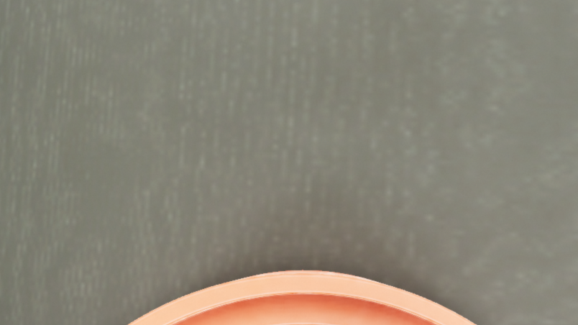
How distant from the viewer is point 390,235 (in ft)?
0.58

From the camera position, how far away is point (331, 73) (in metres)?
0.18

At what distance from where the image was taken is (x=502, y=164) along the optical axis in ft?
0.58

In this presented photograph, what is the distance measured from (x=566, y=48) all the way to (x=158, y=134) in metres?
0.09

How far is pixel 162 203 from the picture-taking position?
0.18 meters

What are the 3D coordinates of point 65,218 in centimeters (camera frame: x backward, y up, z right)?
(-17.8, -1.2, -4.6)

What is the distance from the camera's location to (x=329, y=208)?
177mm

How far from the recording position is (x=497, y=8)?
0.598ft

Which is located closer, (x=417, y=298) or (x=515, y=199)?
(x=417, y=298)

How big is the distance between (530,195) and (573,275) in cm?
1.8

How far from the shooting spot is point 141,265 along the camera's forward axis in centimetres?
17.7

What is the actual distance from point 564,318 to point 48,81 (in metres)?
0.12

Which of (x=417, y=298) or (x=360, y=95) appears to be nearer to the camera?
(x=417, y=298)

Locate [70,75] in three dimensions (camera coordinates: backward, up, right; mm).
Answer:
(-183, 19, -46)

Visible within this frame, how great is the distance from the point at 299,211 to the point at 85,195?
0.04 metres

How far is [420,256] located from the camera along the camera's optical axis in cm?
17.5

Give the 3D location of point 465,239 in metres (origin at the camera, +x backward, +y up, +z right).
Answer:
(-0.176, -0.016, 0.036)

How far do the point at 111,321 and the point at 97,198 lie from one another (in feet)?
0.08

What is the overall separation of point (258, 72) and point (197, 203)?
3.0 centimetres

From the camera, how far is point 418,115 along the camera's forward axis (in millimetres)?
180
